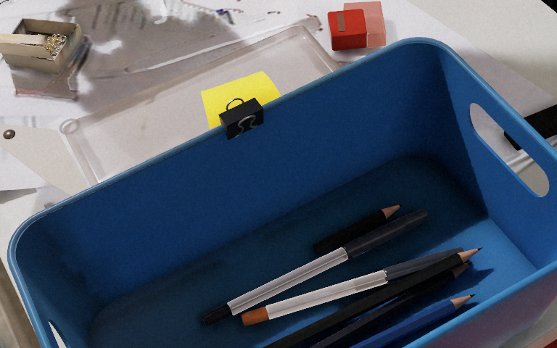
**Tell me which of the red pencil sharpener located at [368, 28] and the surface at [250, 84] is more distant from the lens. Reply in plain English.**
Of the red pencil sharpener located at [368, 28] and the surface at [250, 84], the more distant from the viewpoint is the red pencil sharpener located at [368, 28].

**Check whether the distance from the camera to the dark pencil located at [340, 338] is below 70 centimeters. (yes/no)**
yes

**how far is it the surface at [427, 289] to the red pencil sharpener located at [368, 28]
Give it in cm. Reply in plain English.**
The estimated distance from the red pencil sharpener located at [368, 28] to the surface at [427, 289] is 22.0 centimeters.

